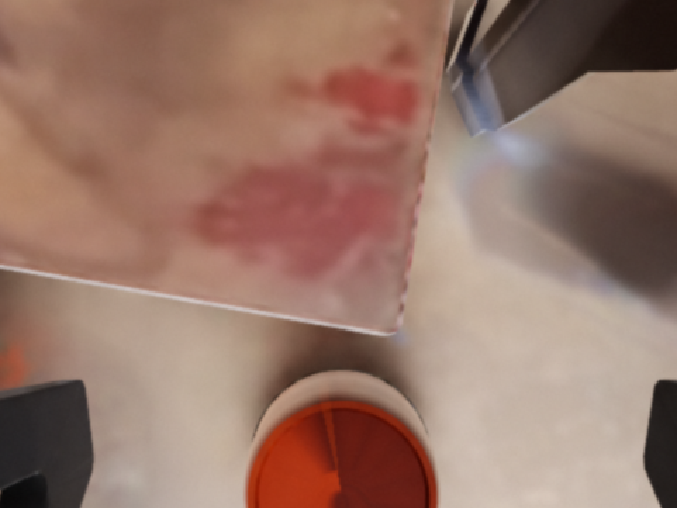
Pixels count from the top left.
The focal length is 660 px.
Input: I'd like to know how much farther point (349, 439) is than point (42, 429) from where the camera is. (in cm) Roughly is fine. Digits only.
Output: 9
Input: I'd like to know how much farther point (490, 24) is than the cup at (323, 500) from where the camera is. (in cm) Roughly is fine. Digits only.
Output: 4
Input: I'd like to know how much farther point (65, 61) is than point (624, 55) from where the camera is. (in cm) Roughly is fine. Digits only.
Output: 3
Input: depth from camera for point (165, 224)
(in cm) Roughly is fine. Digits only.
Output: 18
